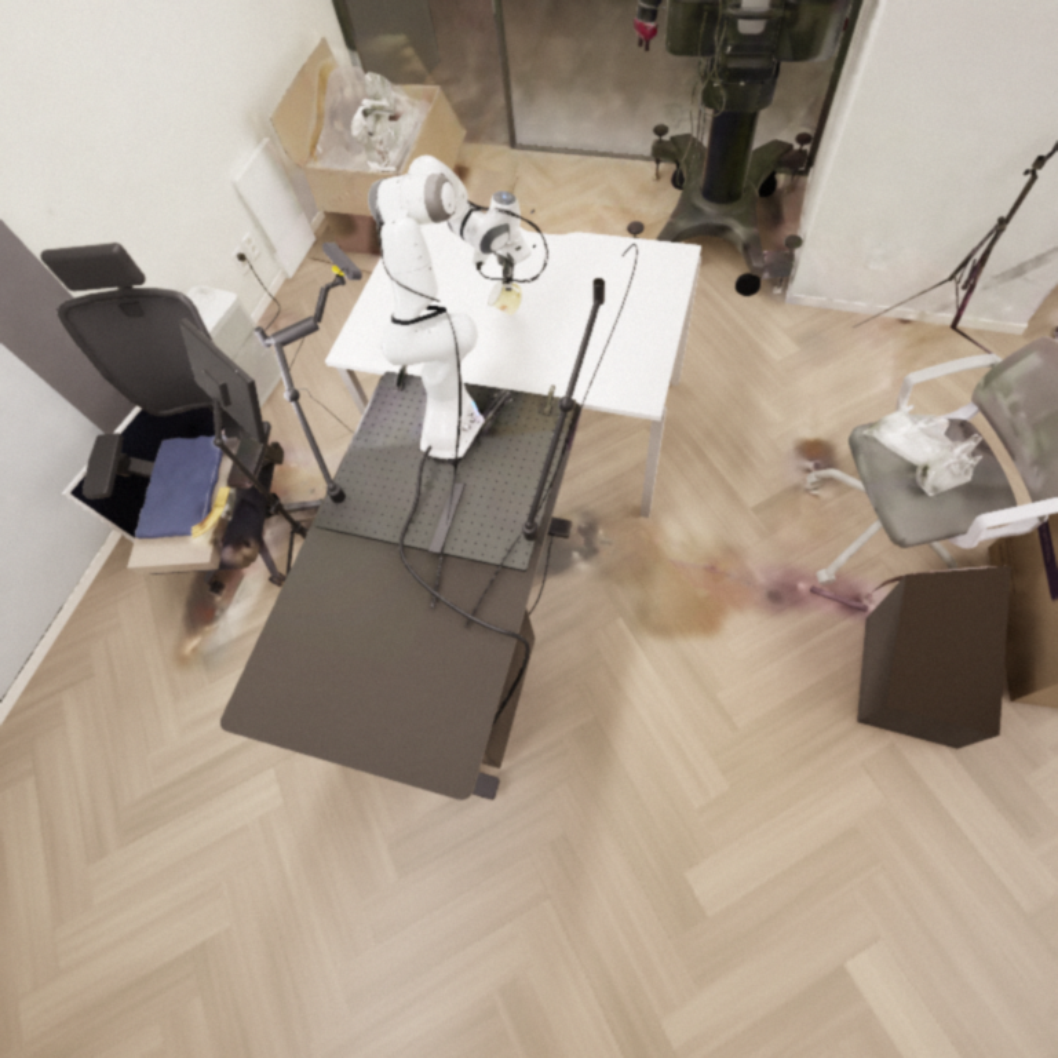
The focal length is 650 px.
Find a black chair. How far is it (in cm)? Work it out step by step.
Location: (163, 383)
Opposite edges: (70, 246), (204, 407)
Size in the image = √((204 - 70)² + (407 - 246)²) = 209 px
True size ≈ 71.8 cm
Depth = focal length × true size / size in the image = 650 × 71.8 / 209 = 223.3 cm
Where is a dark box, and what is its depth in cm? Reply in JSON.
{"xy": [955, 644], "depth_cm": 197.5}
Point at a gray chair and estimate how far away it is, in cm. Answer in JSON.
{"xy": [1021, 378], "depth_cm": 203.2}
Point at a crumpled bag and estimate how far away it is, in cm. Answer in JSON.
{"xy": [959, 466], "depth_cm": 205.1}
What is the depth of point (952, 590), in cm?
197.1
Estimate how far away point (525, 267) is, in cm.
242.1
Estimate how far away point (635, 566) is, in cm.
261.2
